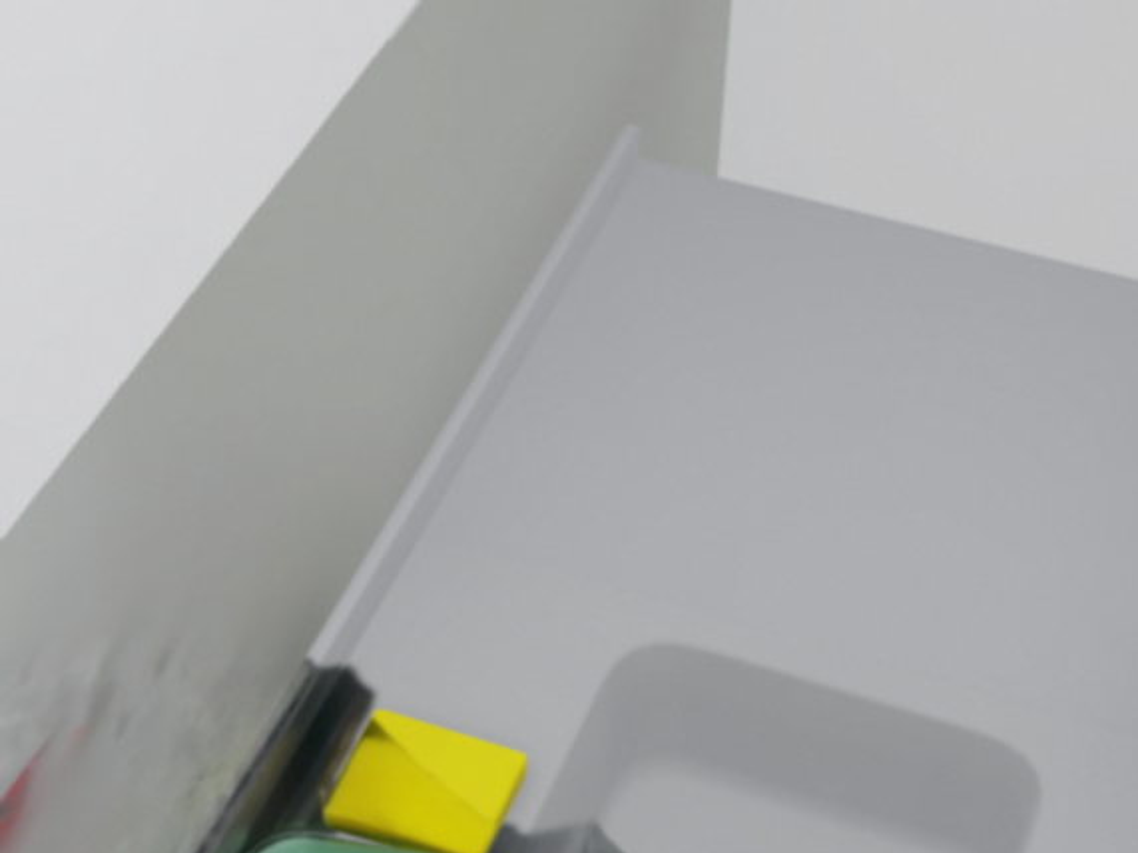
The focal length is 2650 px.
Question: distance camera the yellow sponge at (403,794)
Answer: Approx. 1.70 meters

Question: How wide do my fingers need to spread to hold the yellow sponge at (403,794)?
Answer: Approx. 0.11 meters

